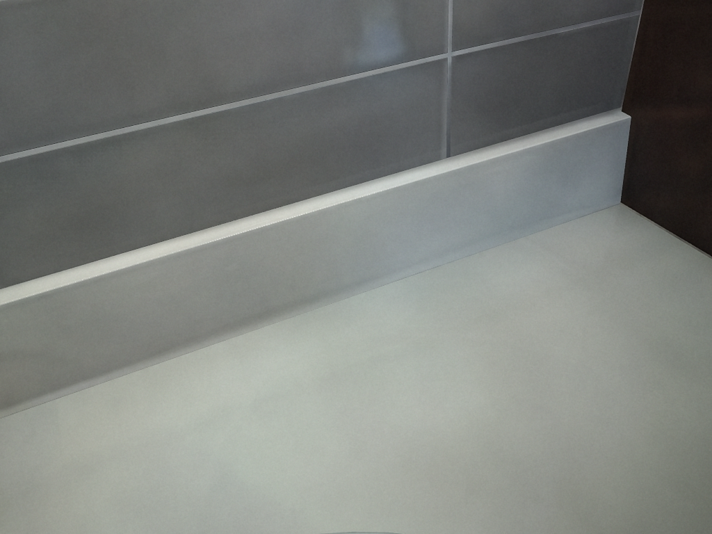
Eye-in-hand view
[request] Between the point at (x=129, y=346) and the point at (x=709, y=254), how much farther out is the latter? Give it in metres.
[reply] 0.093 m
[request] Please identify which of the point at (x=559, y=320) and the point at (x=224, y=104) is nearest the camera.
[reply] the point at (x=224, y=104)
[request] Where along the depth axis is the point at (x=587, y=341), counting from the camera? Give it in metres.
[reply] 0.567 m
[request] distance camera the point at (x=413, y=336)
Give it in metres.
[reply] 0.584 m
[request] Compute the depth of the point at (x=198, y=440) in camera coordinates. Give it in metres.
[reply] 0.506 m
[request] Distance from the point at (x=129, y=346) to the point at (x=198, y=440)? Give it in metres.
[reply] 0.108 m
